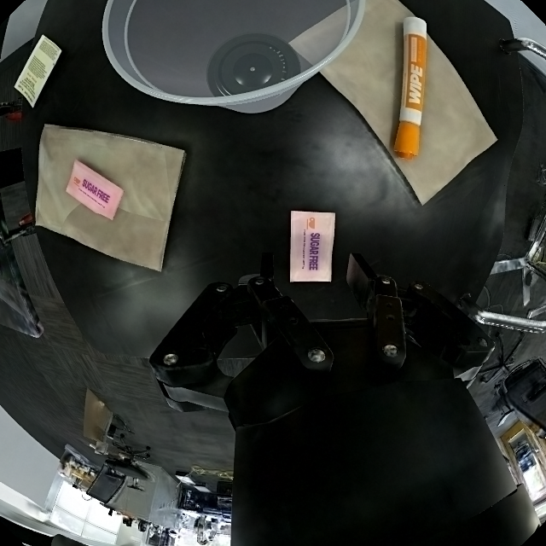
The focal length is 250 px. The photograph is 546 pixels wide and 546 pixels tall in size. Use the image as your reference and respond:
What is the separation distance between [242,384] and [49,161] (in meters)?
0.261

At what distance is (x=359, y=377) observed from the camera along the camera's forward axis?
0.244 feet

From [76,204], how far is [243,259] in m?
0.171

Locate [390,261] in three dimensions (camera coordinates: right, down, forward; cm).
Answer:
(10.5, -1.0, 21.0)

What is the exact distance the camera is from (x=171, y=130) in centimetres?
16.2

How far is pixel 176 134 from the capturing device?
0.164 metres

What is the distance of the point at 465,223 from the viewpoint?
0.190 metres

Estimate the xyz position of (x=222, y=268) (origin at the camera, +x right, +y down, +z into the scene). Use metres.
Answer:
(-0.044, -0.004, 0.216)

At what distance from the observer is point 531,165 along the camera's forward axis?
3.054 feet

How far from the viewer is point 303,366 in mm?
74

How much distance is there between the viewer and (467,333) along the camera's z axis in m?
0.084

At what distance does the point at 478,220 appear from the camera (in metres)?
0.187

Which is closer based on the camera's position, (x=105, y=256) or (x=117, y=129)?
(x=117, y=129)

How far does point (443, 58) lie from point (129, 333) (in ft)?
1.363

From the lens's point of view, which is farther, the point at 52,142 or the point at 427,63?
the point at 52,142

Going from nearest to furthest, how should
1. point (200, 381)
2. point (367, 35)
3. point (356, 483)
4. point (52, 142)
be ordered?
point (356, 483)
point (200, 381)
point (367, 35)
point (52, 142)

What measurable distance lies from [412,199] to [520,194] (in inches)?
70.31
